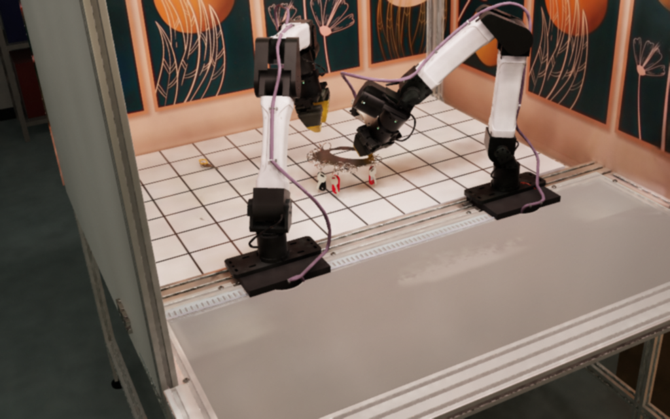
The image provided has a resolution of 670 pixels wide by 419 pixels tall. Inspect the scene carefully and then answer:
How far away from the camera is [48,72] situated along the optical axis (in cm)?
169.8

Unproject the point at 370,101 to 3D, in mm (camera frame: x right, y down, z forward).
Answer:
(81, -244, 1739)

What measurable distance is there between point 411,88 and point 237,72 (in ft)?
2.445

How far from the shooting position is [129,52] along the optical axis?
2.107 m

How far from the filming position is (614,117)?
1.914m

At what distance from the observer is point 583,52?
6.415ft

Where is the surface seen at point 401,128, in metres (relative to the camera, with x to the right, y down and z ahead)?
(0.197, -0.240, 2.273)

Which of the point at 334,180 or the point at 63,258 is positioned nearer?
the point at 334,180

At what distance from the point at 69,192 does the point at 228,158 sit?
17.31 inches

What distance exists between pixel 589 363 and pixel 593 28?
36.54 inches

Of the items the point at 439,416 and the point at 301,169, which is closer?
the point at 439,416

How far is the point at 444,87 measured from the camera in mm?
2583

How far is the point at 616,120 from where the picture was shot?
6.261 feet

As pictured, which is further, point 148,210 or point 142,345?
point 148,210

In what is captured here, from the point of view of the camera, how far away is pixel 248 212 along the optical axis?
1.584 m

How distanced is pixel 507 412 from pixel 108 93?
168.7cm

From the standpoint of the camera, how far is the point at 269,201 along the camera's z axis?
156.4 cm
